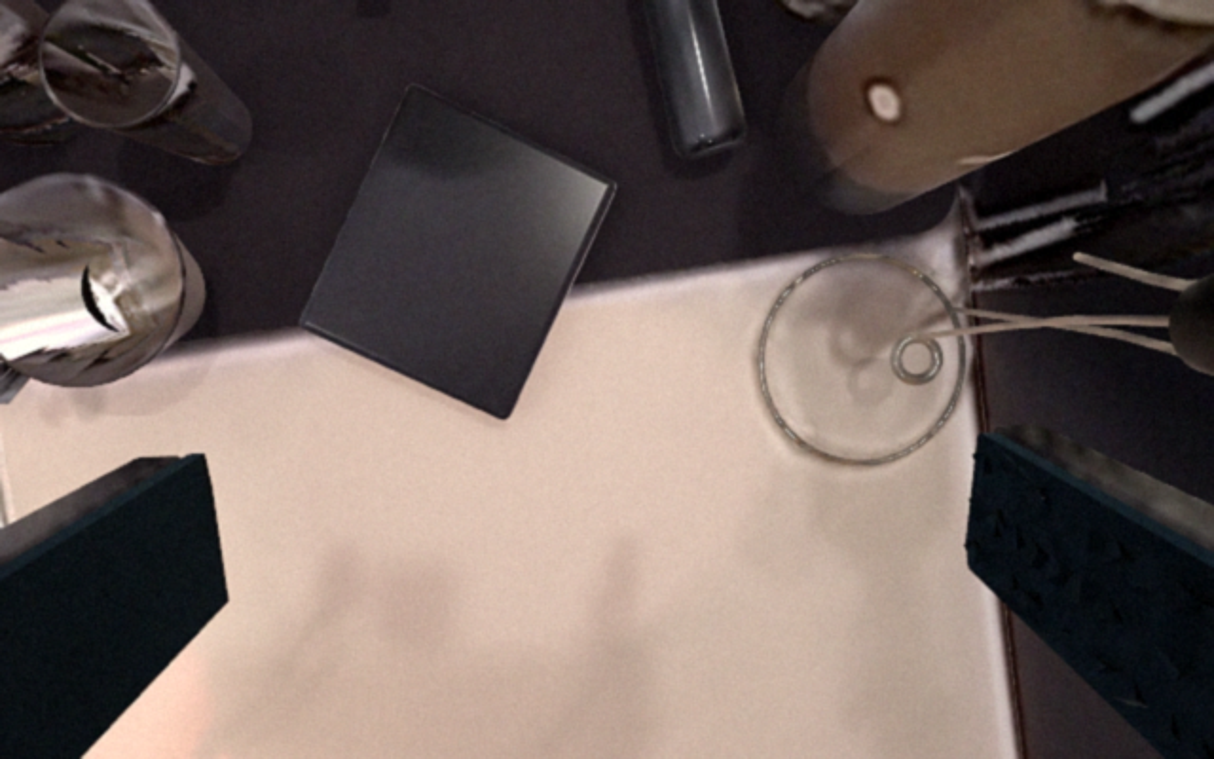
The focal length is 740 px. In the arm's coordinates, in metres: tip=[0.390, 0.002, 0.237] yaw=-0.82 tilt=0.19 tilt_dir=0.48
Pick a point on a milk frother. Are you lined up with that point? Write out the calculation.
Milk frother: at (1195, 342)
Where the gripper would land: (570, 401)
Gap right in the picture ≈ 0.108 m
Gap up in the picture ≈ 0.019 m
Picture right, in the arm's axes = (cos(yaw), sin(yaw)) = (cos(-0.82), sin(-0.82)) = (0.682, -0.731)
Picture up, in the arm's axes = (-sin(yaw), cos(yaw)) = (0.731, 0.682)
Move = gap right × picture right + gap up × picture up = 0.108 × (0.682, -0.731) + 0.019 × (0.731, 0.682) = (0.088, -0.066) m
Target = tip + move = (0.390, 0.002) + (0.088, -0.066) = (0.478, -0.064) m
Length of the move = √(0.088² + (-0.066)²) = 0.110 m
Lined up (within 0.02 m)? 0.110 ≥ 0.02, so no
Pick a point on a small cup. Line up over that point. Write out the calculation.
Small cup: at (137, 54)
Where the gripper would land: (570, 401)
Gap right in the picture ≈ -0.143 m
Gap up in the picture ≈ 0.127 m
Picture right, in the arm's axes = (cos(yaw), sin(yaw)) = (cos(-0.82), sin(-0.82)) = (0.682, -0.731)
Picture up, in the arm's axes = (-sin(yaw), cos(yaw)) = (0.731, 0.682)
Move = gap right × picture right + gap up × picture up = -0.143 × (0.682, -0.731) + 0.127 × (0.731, 0.682) = (-0.005, 0.191) m
Target = tip + move = (0.390, 0.002) + (-0.005, 0.191) = (0.385, 0.193) m
Length of the move = √((-0.005)² + 0.191²) = 0.191 m
Lined up before moving (within 0.02 m)? 0.191 ≥ 0.02, so no
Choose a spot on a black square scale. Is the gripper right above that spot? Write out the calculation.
Black square scale: at (475, 211)
Where the gripper would land: (570, 401)
Gap right in the picture ≈ -0.034 m
Gap up in the picture ≈ 0.075 m
Picture right, in the arm's axes = (cos(yaw), sin(yaw)) = (cos(-0.82), sin(-0.82)) = (0.682, -0.731)
Picture up, in the arm's axes = (-sin(yaw), cos(yaw)) = (0.731, 0.682)
Move = gap right × picture right + gap up × picture up = -0.034 × (0.682, -0.731) + 0.075 × (0.731, 0.682) = (0.032, 0.076) m
Target = tip + move = (0.390, 0.002) + (0.032, 0.076) = (0.422, 0.078) m
Length of the move = √(0.032² + 0.076²) = 0.082 m
Lined up (within 0.02 m)? 0.082 ≥ 0.02, so no
